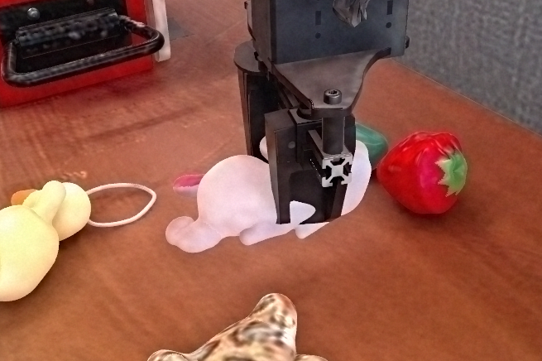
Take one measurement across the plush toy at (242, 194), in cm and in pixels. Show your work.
Real span: about 3.4 cm
Edge pixels: (237, 155), (249, 245)
Span in pixels = sqrt((249 - 237)^2 + (245 - 155)^2) = 91 px
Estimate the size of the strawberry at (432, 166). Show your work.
Real span: about 4.0 cm
Edge pixels: (398, 201), (458, 141)
Span in pixels = sqrt((458 - 398)^2 + (201 - 141)^2) = 85 px
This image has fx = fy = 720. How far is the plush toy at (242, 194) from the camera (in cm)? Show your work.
Distance from the camera = focal length * real span / span in pixels = 720 * 3.4 / 91 = 26.9 cm
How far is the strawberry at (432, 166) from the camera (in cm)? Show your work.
Distance from the camera = focal length * real span / span in pixels = 720 * 4.0 / 85 = 33.9 cm
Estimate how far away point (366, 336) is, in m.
0.281
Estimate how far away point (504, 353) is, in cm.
26.8
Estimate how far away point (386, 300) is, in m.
0.296
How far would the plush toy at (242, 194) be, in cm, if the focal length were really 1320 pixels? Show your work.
Distance from the camera = focal length * real span / span in pixels = 1320 * 3.4 / 91 = 49.3 cm
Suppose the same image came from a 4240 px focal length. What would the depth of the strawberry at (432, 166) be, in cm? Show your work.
Distance from the camera = focal length * real span / span in pixels = 4240 * 4.0 / 85 = 199.5 cm
